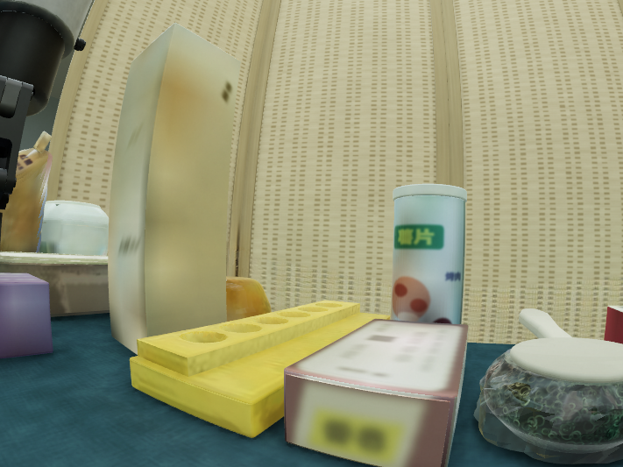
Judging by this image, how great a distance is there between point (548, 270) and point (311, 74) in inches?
28.95

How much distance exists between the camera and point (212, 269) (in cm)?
23.4

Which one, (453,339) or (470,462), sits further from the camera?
(453,339)

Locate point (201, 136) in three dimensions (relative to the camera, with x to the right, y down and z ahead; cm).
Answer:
(-7.5, -6.6, 22.3)

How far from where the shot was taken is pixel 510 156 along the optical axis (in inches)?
25.82

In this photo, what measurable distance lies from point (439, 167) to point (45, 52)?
0.743m

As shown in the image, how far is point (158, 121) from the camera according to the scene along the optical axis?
7.50 inches

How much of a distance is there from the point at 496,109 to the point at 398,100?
0.774ft

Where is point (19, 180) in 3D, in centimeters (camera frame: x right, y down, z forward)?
(-34.1, -6.2, 30.2)

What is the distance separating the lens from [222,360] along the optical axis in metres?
0.153

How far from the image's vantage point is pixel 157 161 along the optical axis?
19.2 centimetres

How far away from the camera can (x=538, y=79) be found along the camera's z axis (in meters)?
0.617

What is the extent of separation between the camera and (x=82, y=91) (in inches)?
21.69

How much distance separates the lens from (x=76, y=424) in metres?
0.100

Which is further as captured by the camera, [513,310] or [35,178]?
[513,310]

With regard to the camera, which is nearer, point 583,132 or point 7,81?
point 7,81

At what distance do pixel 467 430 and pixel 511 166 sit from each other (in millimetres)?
692
